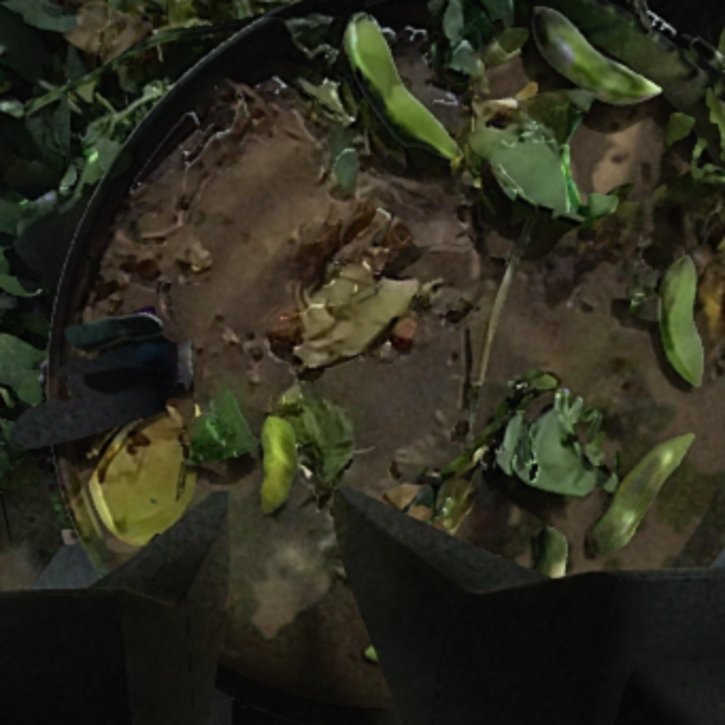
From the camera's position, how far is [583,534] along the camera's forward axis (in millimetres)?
198

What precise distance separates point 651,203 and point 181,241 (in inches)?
6.22

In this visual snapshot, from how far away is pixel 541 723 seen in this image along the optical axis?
47 mm

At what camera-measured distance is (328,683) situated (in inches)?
6.43

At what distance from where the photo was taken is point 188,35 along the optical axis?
135 mm

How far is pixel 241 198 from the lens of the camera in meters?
0.141

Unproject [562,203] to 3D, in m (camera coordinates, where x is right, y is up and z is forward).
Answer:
(0.055, 0.047, 0.170)

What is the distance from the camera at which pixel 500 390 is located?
0.179 m

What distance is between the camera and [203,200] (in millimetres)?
137

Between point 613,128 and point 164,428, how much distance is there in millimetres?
183

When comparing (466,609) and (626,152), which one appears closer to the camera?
(466,609)

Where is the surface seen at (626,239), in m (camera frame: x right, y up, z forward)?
(0.080, 0.038, 0.186)

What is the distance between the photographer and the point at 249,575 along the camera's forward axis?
0.489 ft

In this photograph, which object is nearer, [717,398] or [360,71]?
[360,71]

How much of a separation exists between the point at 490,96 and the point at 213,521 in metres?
0.161

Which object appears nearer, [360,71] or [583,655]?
[583,655]

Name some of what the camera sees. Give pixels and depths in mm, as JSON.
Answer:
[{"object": "green leaves", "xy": [532, 449], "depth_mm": 171}]
